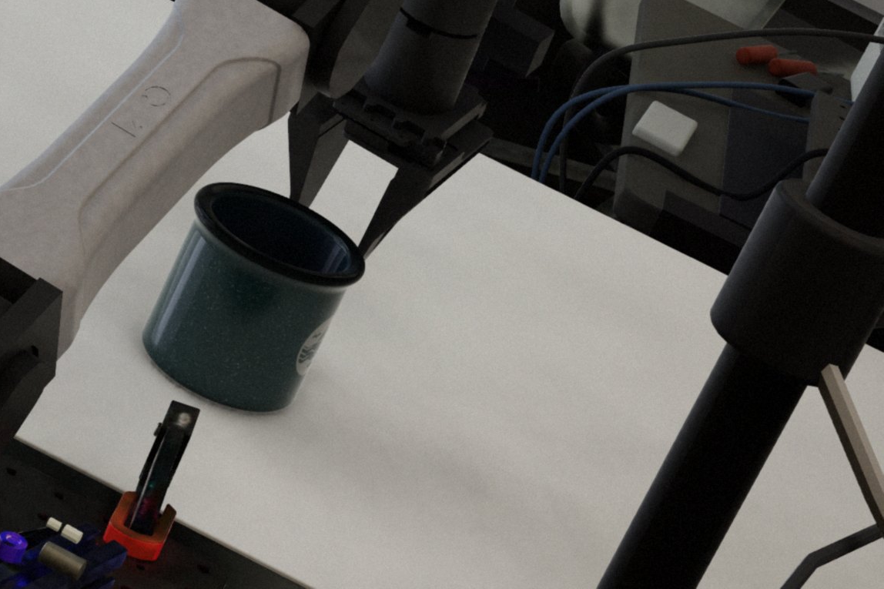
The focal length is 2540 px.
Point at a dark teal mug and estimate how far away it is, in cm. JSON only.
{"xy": [221, 314], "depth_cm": 141.3}
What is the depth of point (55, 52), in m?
1.82
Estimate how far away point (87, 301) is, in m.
1.11
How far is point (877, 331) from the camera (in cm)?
233.1
